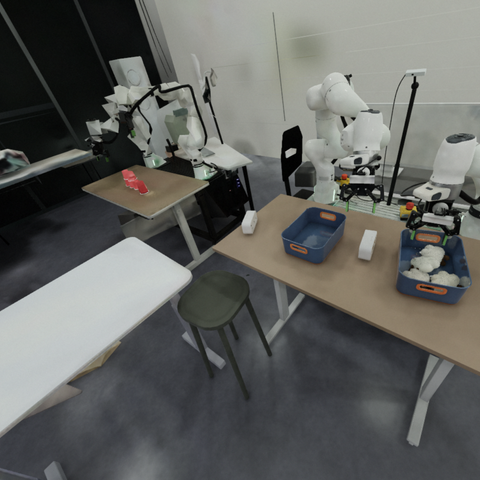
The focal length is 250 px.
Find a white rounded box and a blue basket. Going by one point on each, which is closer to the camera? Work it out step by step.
White rounded box: pixel (370, 243), depth ≈ 98.4 cm
Blue basket: pixel (322, 238), depth ≈ 113.5 cm
Comparison: 98.4 < 113.5
Answer: white rounded box
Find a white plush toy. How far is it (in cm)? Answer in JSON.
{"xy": [435, 253], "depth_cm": 91.8}
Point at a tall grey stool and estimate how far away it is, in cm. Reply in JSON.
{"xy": [227, 290], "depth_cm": 121.0}
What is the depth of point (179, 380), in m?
1.593
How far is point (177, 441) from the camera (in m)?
1.341
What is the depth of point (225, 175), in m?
2.371
